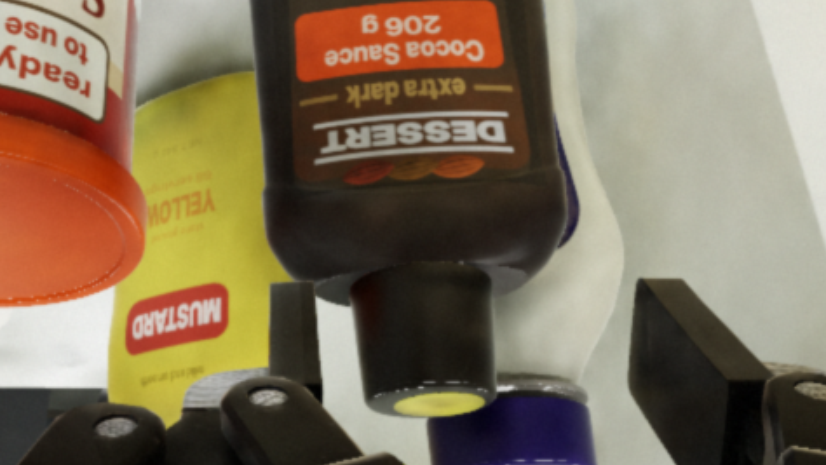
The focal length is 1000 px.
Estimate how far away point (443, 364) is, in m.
0.201
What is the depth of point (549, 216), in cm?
21.9
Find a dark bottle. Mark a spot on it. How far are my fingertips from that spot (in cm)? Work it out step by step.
Where the fingertips would meet: at (467, 326), depth ≈ 17.3 cm
Dark bottle: at (436, 122), depth ≈ 22.8 cm
Forward = object depth − fingertip depth = 22.8 − 17.3 = 5.5 cm
Right of the fingertips ≈ 0.3 cm
Down from the fingertips ≈ -3.9 cm
Distance = √(forward² + right² + down²) = √(5.5² + 0.3² + (-3.9)²) = 6.7 cm
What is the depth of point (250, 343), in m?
0.325
